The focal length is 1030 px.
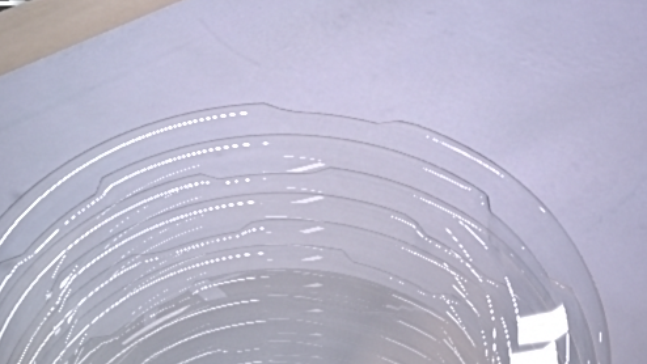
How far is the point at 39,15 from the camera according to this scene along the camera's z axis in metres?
0.470

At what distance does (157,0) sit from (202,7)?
0.046 metres

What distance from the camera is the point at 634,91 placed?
398 mm

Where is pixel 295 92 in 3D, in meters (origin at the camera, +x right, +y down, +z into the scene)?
(-0.011, -0.034, 0.397)

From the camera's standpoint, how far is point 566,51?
418mm

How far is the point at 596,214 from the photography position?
0.346 m

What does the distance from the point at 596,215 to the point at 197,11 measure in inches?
7.59

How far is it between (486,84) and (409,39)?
0.042 m

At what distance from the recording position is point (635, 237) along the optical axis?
0.337 meters

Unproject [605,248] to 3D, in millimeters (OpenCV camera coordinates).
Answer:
(91, 21, 334)

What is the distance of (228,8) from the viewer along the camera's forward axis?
442 millimetres

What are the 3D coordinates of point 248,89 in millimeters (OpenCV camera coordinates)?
(-29, -36, 398)

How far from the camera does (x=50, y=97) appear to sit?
394 mm

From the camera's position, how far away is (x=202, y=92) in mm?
397

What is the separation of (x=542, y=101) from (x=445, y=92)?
37mm

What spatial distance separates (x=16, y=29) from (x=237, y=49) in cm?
11.2

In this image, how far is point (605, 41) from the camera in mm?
424

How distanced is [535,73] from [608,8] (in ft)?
0.203
